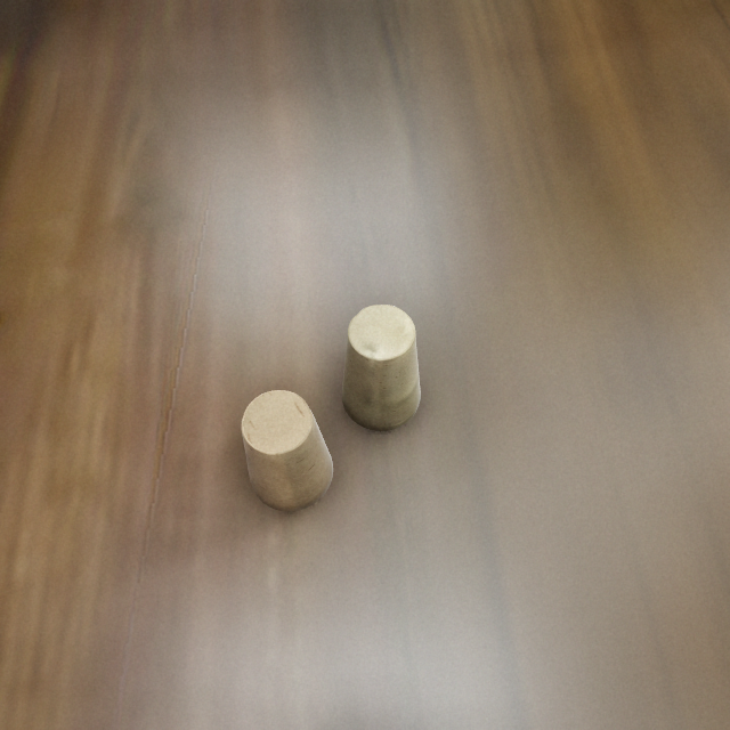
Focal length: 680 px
From where the picture was taken, the pale cork at (392, 340) is about 16cm away.
The estimated depth of the surface at (366, 416) from the camera is 18cm.
From the camera's viewpoint, the closer of the tan cork at (298, 473) and the surface at (165, 455) is the tan cork at (298, 473).
By my estimate, the surface at (146, 608) is 16cm from the camera.
The photo places the surface at (712, 564) at a depth of 16cm.
Taking depth into account, the tan cork at (298, 473) and the pale cork at (392, 340) are 4cm apart.
